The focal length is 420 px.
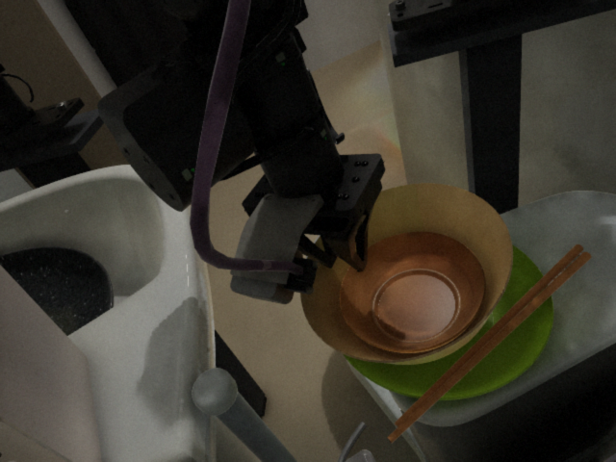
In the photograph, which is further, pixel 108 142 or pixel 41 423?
pixel 108 142

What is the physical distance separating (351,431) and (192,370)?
0.92 m

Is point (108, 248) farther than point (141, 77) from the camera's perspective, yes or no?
Yes

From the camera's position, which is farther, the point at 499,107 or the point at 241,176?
the point at 241,176

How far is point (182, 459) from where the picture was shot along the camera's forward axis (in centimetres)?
21.3

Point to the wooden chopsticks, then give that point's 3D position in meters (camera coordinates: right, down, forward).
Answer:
[560,265], at (0.217, 0.029, 0.364)

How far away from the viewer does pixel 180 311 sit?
28.4cm

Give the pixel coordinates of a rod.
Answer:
(243,423)

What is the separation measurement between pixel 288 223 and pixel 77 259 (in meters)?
0.33

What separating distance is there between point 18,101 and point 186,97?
478mm

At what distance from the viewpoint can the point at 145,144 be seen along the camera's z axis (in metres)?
0.22

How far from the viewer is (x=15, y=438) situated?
0.17 m

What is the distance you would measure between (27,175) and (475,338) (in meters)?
0.64

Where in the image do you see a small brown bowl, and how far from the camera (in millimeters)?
(394, 286), 411 millimeters

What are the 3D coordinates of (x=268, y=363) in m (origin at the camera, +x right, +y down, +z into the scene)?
(-0.119, 0.395, 1.267)

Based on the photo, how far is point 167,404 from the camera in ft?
0.77

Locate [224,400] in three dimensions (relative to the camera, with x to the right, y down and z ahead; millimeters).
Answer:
(-45, 93, 231)

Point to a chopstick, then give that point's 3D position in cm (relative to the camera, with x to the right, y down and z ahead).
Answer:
(468, 366), at (12.2, 10.3, 32.3)

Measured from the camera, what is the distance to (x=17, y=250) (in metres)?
0.50

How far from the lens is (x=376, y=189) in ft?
1.04

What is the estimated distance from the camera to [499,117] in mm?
509
